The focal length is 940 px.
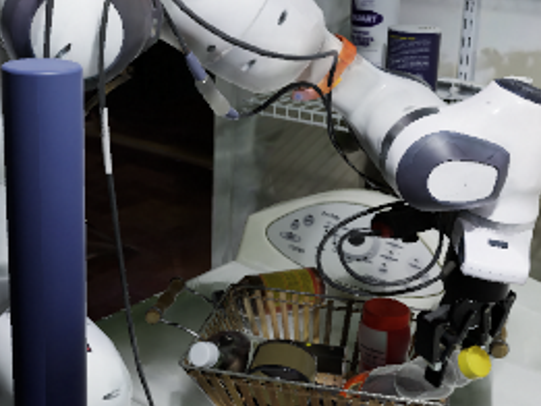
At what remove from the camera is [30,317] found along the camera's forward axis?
0.432 metres

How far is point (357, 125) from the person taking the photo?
0.991 m

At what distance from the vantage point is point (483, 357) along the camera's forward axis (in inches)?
41.82

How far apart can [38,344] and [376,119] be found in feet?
1.937

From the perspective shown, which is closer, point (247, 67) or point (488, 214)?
point (247, 67)

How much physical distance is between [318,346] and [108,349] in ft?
1.824

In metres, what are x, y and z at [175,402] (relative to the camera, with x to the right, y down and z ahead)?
(-0.128, 0.268, 1.260)

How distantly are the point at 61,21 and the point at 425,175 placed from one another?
386 mm

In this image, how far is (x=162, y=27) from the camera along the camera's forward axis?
76.5 centimetres

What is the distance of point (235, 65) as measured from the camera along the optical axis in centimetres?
79.5

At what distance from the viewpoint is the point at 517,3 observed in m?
1.633

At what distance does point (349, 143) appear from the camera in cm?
190.9

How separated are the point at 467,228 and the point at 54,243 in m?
0.616

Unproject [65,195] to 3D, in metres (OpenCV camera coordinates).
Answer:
(-0.092, -0.003, 0.417)

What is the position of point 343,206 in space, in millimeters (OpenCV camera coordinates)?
(124, 5, 1612)

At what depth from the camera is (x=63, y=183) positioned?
41.5 cm

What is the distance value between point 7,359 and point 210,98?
0.942 feet

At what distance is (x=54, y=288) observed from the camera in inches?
16.85

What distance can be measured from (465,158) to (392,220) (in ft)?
0.493
